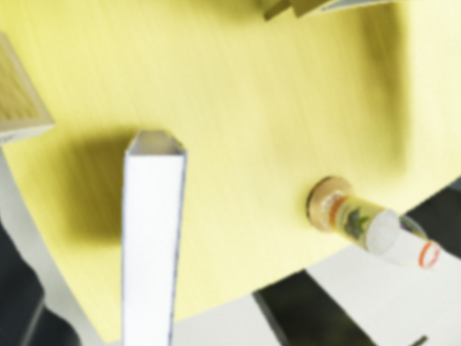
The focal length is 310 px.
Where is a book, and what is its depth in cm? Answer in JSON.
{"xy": [164, 166], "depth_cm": 17.8}
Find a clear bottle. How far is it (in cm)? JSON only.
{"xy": [403, 249], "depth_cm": 27.9}
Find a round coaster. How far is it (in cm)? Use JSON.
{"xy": [333, 181], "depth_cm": 45.0}
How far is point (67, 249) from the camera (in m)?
0.430
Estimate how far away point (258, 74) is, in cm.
40.8
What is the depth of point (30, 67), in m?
0.365
